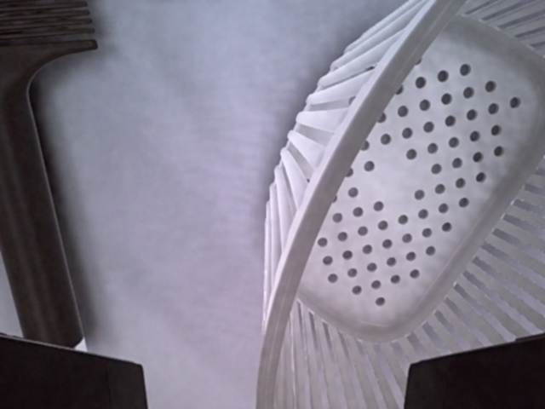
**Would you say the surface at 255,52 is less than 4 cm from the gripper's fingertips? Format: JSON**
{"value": false}

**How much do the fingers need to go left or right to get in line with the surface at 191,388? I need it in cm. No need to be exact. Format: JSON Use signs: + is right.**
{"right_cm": -4}

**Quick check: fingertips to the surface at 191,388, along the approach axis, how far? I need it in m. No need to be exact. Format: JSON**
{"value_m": 0.08}

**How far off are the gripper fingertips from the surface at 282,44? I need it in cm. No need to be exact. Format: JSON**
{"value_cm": 10}

